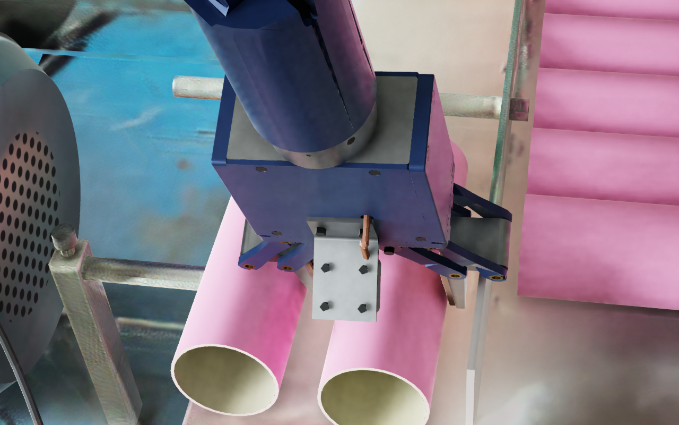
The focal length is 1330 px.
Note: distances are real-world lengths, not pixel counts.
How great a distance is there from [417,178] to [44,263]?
41.9 centimetres

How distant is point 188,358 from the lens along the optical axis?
25.85 inches

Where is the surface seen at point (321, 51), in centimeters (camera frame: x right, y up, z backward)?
(-0.6, 5.0, -41.6)

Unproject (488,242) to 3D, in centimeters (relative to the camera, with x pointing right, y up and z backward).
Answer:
(6.7, -1.3, -59.7)

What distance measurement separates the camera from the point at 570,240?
66.3 cm

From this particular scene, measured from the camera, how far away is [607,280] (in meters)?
0.664

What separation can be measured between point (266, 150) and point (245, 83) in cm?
7.1

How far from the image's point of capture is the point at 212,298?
642 mm

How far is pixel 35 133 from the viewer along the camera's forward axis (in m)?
0.816

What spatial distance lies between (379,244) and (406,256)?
0.088 ft

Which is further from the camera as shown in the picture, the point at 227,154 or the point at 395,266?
the point at 395,266

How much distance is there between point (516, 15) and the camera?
2.568 feet

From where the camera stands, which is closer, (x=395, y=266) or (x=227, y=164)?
(x=227, y=164)

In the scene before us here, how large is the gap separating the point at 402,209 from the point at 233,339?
13.8cm

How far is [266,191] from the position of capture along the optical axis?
51.9 centimetres

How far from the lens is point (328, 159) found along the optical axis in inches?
19.04

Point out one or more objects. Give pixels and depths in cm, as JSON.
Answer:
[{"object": "guide rail", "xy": [515, 26], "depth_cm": 77.5}]

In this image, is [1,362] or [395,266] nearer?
[395,266]
